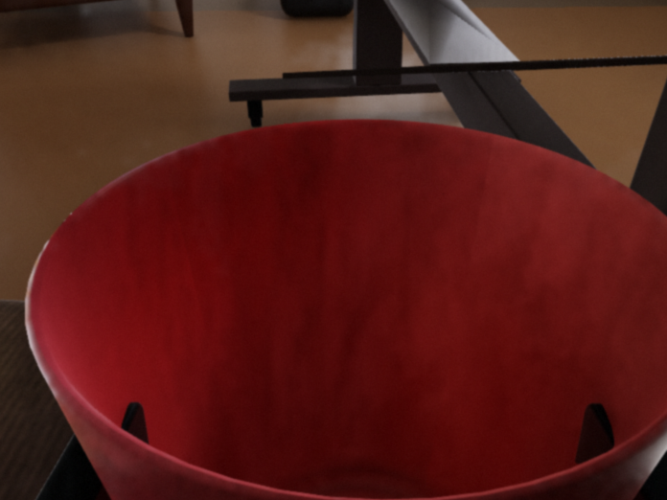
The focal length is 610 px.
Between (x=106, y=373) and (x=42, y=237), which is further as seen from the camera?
(x=42, y=237)

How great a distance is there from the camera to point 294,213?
0.372 feet

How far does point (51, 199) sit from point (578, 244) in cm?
119.7

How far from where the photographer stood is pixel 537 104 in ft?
1.859

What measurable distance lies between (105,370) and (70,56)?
1923 mm

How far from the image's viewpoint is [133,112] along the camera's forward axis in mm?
1454

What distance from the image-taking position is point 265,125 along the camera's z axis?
1397mm

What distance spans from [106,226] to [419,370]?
0.072 metres

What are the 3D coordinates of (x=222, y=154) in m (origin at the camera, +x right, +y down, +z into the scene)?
(-0.018, -0.016, 0.102)

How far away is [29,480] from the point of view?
0.562 feet

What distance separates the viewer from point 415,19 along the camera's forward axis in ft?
2.419

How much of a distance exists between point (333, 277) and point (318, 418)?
35 mm

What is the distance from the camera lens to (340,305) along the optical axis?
12.4 centimetres

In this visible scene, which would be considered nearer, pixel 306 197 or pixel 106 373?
pixel 106 373

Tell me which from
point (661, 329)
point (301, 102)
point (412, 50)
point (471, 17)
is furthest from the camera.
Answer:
point (412, 50)

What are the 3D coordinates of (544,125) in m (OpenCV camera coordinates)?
(0.186, -0.110, 0.534)

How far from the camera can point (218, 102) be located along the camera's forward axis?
1.501 m

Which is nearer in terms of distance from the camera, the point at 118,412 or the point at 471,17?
the point at 118,412

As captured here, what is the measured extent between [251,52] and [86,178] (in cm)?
76.9

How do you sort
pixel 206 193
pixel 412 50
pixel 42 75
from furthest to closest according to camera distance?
1. pixel 412 50
2. pixel 42 75
3. pixel 206 193

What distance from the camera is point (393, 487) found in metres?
0.142

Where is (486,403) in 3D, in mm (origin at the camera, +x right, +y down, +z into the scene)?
(30, 31, 121)

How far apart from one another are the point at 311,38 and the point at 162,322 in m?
1.903
